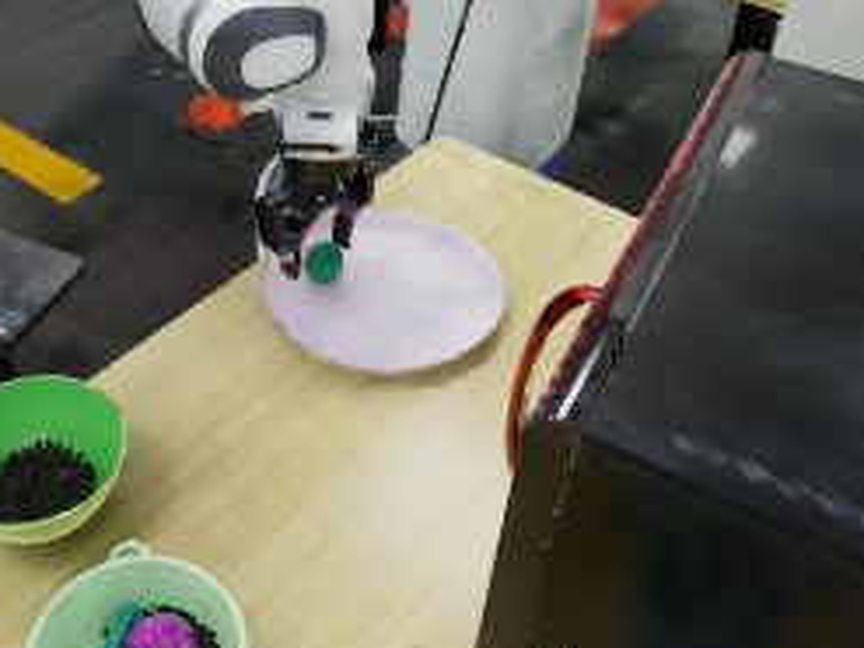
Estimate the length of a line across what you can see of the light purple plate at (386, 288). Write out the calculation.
Physical span ≈ 24.8 cm
Edge pixels: (263, 292), (507, 292)
Span in the image = 507 - 263 = 244 px
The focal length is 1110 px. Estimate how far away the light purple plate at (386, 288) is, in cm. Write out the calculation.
Distance = focal length * physical span / span in the image = 1110 * 24.8 / 244 = 112.8 cm
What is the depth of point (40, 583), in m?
0.89
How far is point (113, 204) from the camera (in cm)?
266.3
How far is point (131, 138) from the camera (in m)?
2.90
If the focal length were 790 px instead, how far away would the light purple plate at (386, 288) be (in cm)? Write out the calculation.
Distance = focal length * physical span / span in the image = 790 * 24.8 / 244 = 80.3 cm
